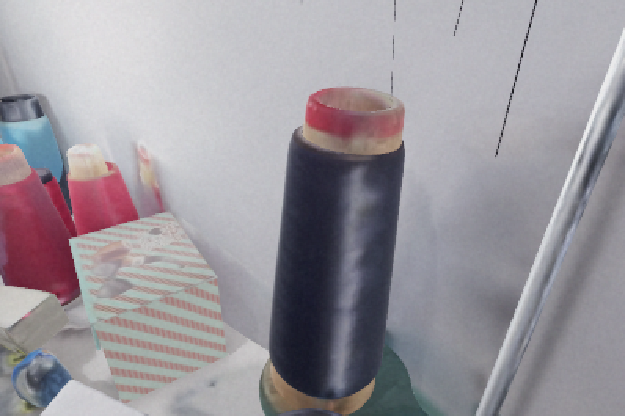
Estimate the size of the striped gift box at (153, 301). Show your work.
True size ~ 15.9 cm
Edge pixels: (131, 221), (175, 379)
Size in pixels = sqrt((175 - 131)**2 + (379 - 221)**2) = 164 px
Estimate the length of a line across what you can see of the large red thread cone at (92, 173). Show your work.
True size ~ 8.7 cm
Edge pixels: (84, 143), (108, 227)
Size in pixels = sqrt((108 - 84)**2 + (227 - 143)**2) = 87 px
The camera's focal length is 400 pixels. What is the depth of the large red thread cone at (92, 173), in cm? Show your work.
Distance = focal length * true size / size in pixels = 400 * 8.7 / 87 = 40.0 cm
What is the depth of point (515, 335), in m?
0.133
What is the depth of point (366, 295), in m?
0.183
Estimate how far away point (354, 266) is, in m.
0.172
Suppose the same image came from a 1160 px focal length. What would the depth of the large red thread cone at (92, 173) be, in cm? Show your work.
Distance = focal length * true size / size in pixels = 1160 * 8.7 / 87 = 116.0 cm
